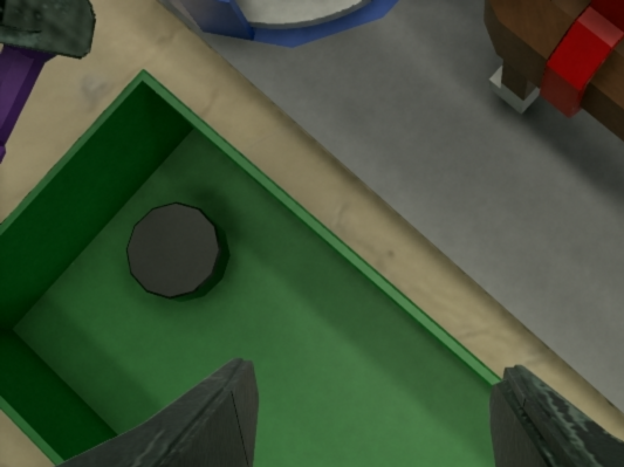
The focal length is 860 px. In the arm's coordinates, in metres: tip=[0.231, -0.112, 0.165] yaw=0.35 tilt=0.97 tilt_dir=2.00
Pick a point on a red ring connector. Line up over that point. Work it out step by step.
Red ring connector: pixel (604, 35)
Where the gripper would land: (435, 377)
Error right in the image ≈ 0.061 m
Error up in the image ≈ 0.108 m
Image right, in the arm's axes = (cos(yaw), sin(yaw)) = (cos(0.35), sin(0.35)) = (0.939, 0.343)
Image up, in the arm's axes = (-sin(yaw), cos(yaw)) = (-0.343, 0.939)
Move = error right × image right + error up × image up = 0.061 × (0.939, 0.343) + 0.108 × (-0.343, 0.939) = (0.020, 0.122) m
New position = tip + move = (0.231, -0.112) + (0.020, 0.122) = (0.251, 0.010) m
Length of the move = √(0.020² + 0.122²) = 0.124 m
Lined up before the move (within 0.02 m)? 0.124 ≥ 0.02, so no
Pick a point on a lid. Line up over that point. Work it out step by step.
Lid: pixel (164, 251)
Where the gripper would land: (435, 377)
Error right in the image ≈ -0.117 m
Error up in the image ≈ 0.053 m
Image right, in the arm's axes = (cos(yaw), sin(yaw)) = (cos(0.35), sin(0.35)) = (0.939, 0.343)
Image up, in the arm's axes = (-sin(yaw), cos(yaw)) = (-0.343, 0.939)
Move = error right × image right + error up × image up = -0.117 × (0.939, 0.343) + 0.053 × (-0.343, 0.939) = (-0.128, 0.010) m
New position = tip + move = (0.231, -0.112) + (-0.128, 0.010) = (0.103, -0.102) m
Length of the move = √((-0.128)² + 0.010²) = 0.128 m
Lined up before the move (within 0.02 m)? 0.128 ≥ 0.02, so no
